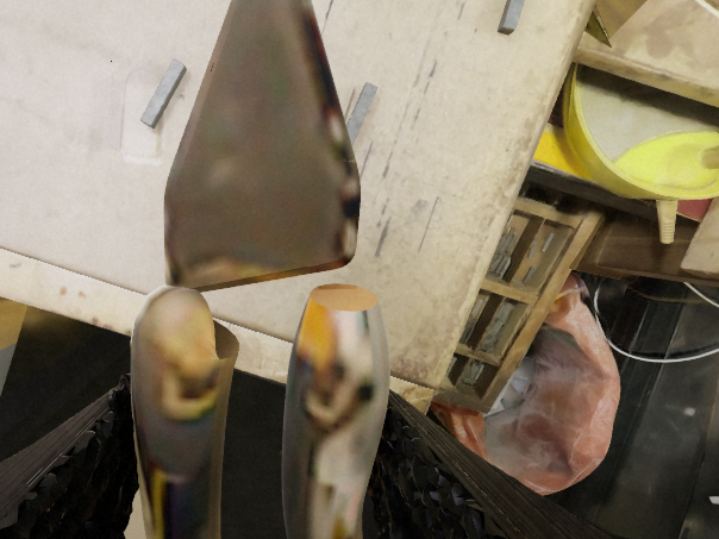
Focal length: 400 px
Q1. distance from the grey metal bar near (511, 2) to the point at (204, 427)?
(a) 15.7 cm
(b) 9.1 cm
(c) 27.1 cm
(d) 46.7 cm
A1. a

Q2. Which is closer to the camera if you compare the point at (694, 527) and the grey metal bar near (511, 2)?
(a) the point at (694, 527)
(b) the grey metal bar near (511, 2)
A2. b

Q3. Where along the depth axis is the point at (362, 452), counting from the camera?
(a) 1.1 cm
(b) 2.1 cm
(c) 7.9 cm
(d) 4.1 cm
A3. c

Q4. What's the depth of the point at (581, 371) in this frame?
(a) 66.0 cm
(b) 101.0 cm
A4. a

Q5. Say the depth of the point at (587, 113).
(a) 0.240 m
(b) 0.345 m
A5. b

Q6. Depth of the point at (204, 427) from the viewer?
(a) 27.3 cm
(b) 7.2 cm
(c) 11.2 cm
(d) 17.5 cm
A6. b

